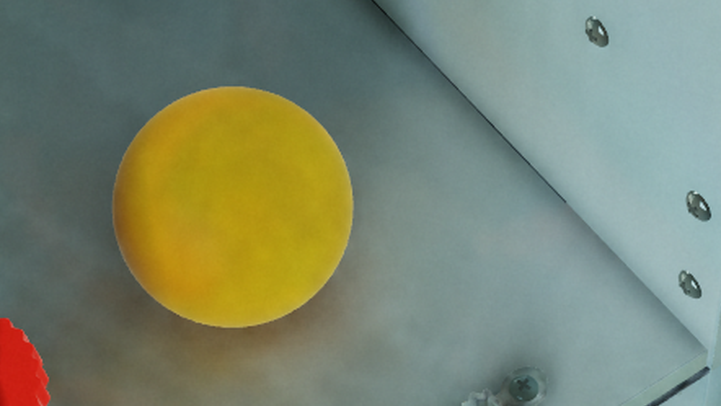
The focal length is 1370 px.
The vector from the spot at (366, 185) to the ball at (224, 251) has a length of 0.08 m.
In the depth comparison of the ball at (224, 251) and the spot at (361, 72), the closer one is the ball at (224, 251).
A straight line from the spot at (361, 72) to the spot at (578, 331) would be 0.11 m long.
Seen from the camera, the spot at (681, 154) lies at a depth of 0.32 m.
